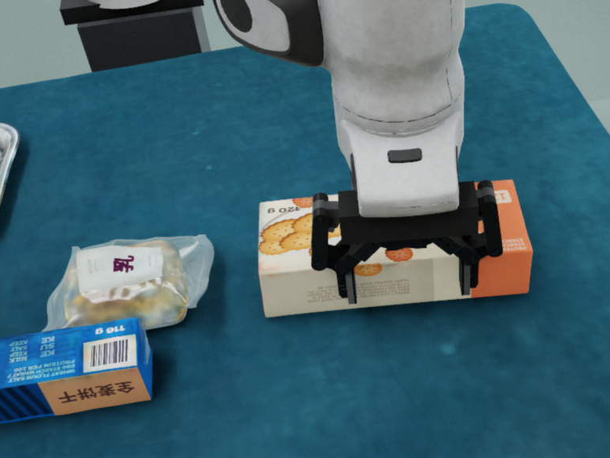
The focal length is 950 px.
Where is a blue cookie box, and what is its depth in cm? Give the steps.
Position in the image: (22, 365)
Edge pixels: (56, 329), (69, 413)
Size in the image = sqrt((69 - 56)**2 + (413 - 329)**2) = 85 px
True size ~ 6.6 cm
Distance from the camera = focal length * true size / size in the image = 950 * 6.6 / 85 = 73.8 cm
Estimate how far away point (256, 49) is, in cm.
61.6
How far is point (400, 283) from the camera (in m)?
0.789
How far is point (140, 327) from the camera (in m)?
0.756
